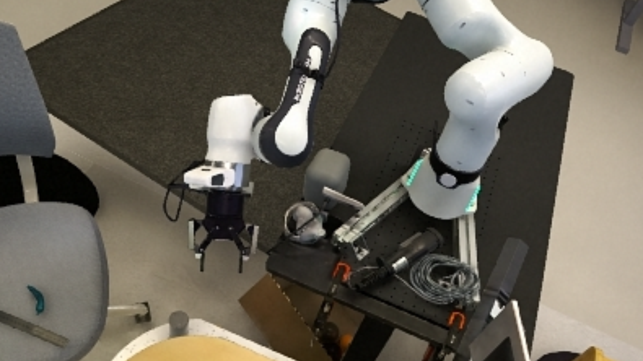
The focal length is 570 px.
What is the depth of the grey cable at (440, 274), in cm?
131.5
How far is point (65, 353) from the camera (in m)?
1.303
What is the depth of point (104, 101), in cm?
242.3
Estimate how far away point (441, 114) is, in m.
1.659
